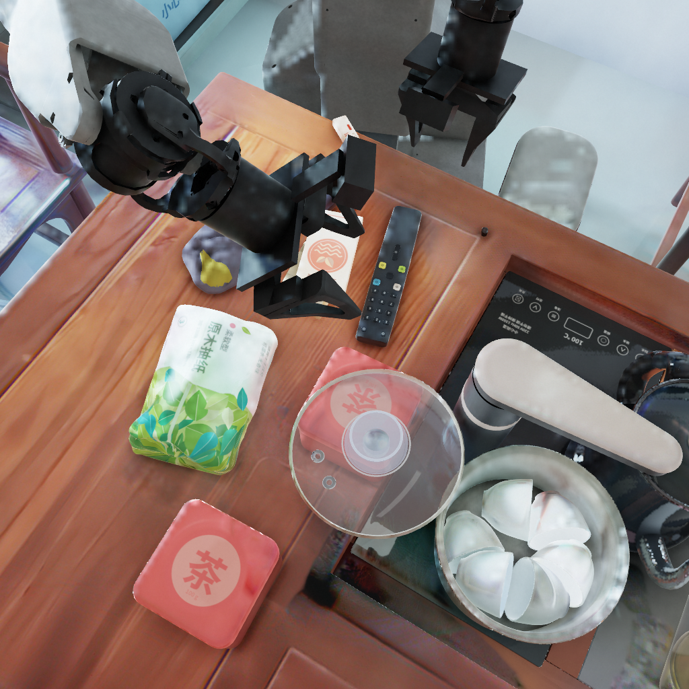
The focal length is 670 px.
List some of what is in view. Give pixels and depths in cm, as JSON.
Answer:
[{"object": "black remote control", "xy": [387, 260], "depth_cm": 75.3}, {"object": "glass pot lid", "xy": [358, 431], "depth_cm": 57.2}, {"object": "red square slab", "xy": [190, 570], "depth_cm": 55.9}]

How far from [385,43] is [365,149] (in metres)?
0.682

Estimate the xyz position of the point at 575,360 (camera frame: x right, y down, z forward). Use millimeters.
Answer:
(259, 18, 749)

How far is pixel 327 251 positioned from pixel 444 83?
22.5 centimetres

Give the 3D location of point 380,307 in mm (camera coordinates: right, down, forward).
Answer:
(39, -41, 727)

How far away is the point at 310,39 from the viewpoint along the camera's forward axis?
1.339m

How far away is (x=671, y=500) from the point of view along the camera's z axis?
540 mm

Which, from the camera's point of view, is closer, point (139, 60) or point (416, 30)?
point (139, 60)

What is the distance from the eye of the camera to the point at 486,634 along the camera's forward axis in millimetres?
626

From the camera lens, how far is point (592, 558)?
2.021ft

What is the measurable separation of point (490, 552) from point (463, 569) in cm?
2.8

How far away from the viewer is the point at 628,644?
626 millimetres

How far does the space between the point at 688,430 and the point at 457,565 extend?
23.5 centimetres

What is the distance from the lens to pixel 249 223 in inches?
19.34

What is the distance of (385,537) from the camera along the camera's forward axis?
56.1 cm

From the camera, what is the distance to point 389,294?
73.4 centimetres

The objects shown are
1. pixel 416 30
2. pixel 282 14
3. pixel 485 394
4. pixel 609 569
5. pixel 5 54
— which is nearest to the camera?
pixel 485 394

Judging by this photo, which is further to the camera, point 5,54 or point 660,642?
point 5,54
